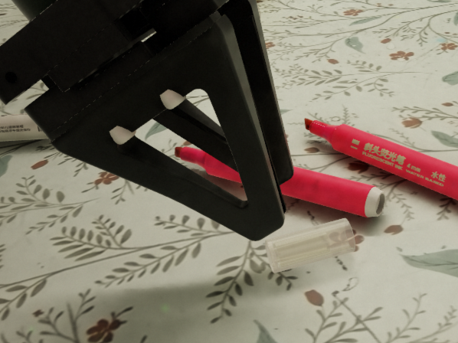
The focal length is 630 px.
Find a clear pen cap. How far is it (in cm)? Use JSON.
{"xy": [315, 246], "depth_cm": 26.6}
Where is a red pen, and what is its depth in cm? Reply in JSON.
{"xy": [336, 197], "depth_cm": 29.6}
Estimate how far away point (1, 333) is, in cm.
25.5
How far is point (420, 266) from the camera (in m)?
0.269
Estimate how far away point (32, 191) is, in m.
0.338
